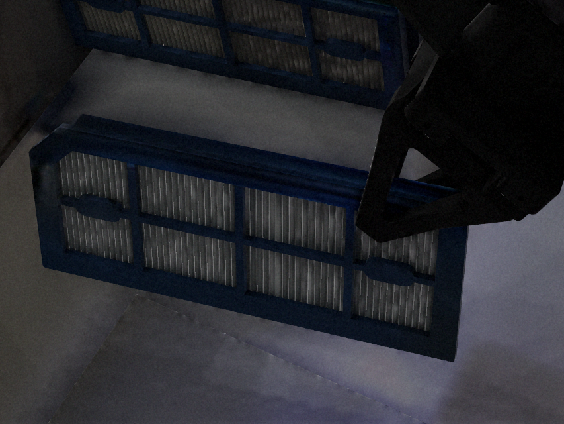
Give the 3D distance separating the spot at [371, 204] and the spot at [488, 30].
~10 centimetres

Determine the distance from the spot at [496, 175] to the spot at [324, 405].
~18 centimetres

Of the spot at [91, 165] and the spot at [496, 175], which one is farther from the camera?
the spot at [91, 165]

